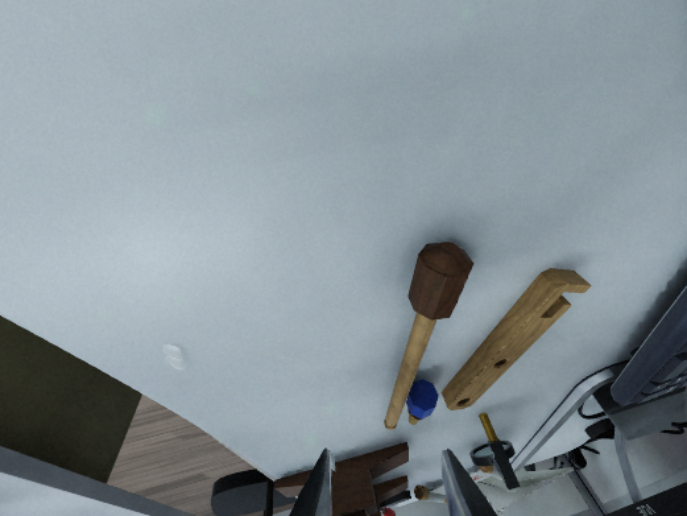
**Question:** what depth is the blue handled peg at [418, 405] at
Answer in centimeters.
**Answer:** 17.6

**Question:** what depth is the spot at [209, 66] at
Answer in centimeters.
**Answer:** 6.9

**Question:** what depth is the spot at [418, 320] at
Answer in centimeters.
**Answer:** 12.8

